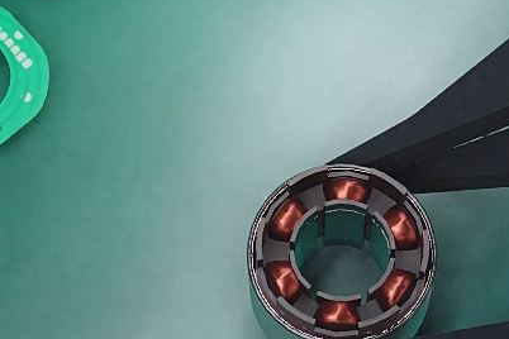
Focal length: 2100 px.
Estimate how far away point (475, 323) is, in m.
0.54
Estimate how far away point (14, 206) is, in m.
0.54
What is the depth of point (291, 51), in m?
0.56
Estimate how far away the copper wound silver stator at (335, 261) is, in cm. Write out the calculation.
Real size ~ 4.5 cm
Edge pixels: (249, 290), (432, 229)
Apparent size = sqrt((432 - 249)**2 + (290 - 229)**2) = 193 px
Depth = focal length * real size / apparent size = 2100 * 4.5 / 193 = 49.0 cm
